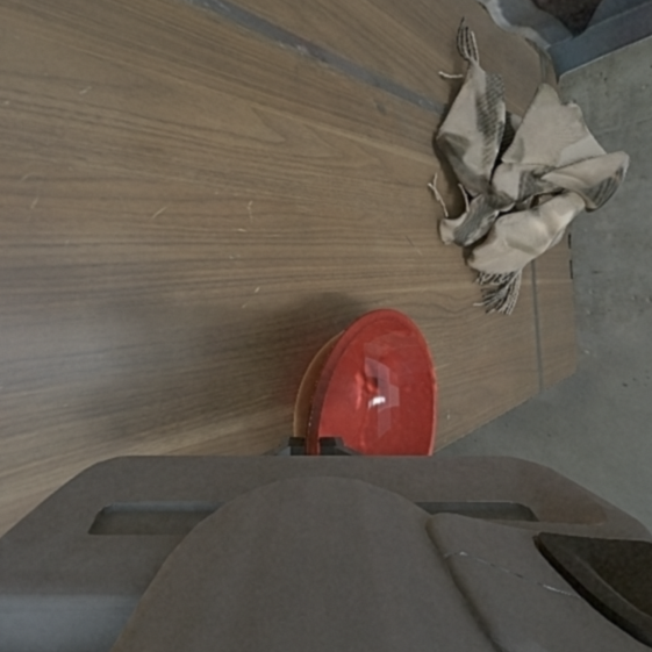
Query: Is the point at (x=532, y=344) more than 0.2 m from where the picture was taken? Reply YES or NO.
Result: YES.
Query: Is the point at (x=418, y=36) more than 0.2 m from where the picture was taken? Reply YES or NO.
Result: YES.
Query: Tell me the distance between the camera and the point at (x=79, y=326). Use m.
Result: Approx. 0.178 m.
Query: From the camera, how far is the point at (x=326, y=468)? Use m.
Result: Approx. 0.136 m.
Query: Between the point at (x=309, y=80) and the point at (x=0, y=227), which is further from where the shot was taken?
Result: The point at (x=309, y=80).
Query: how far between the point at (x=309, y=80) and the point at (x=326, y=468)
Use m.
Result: Approx. 0.333 m.
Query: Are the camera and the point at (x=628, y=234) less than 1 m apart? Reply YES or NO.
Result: YES.
